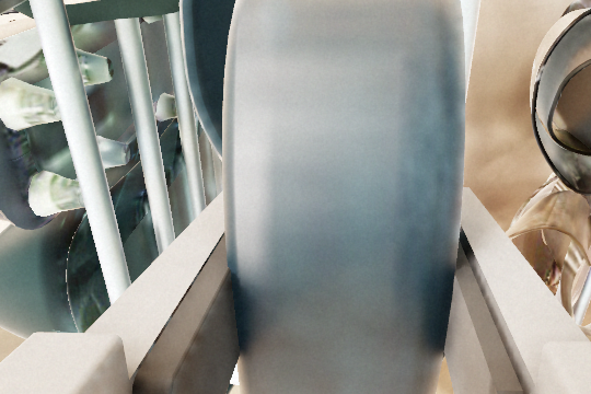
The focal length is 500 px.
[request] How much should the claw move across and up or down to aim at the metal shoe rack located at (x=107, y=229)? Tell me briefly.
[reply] Just 4.2in to the left and 2.1in down.
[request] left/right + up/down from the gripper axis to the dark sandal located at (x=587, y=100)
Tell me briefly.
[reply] The gripper should go 6.3in to the right and 1.0in down.
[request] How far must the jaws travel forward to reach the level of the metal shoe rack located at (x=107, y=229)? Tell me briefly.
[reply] About 4.7in.
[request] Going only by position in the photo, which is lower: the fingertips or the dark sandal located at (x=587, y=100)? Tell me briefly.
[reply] The fingertips are lower in the photo.
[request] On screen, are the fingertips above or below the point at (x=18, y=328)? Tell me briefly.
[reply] In the camera image, the fingertips are above the point at (x=18, y=328).
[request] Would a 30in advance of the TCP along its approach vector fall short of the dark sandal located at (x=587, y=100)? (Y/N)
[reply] N.
